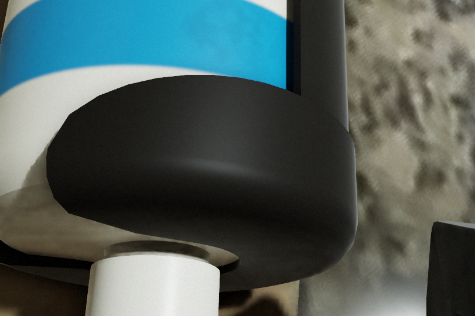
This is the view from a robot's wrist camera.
Operator: Find the distance between the surface at (x=392, y=31) and the camera. Reply in plain English.
Robot: 17.3 cm or so.
Operator: How far must the end effector travel sideways and vertically to aim directly at the surface at (x=392, y=31)? Reply in plain English.
Robot: 4.2 cm to the right and 2.0 cm up in the end effector's frame.
